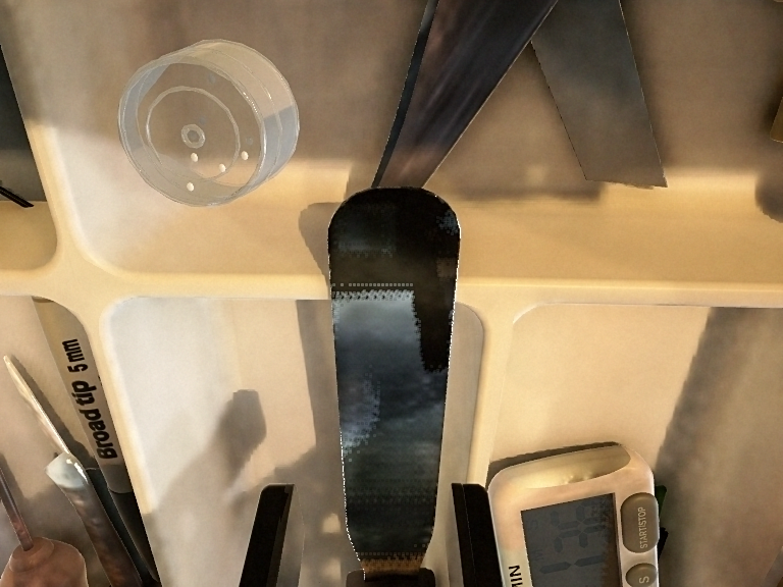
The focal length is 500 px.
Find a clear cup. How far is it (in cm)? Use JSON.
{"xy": [231, 112], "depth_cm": 10.8}
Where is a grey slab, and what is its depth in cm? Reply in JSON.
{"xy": [604, 108], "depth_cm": 12.8}
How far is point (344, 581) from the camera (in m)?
0.22
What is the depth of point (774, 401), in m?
0.15
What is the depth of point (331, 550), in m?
0.21
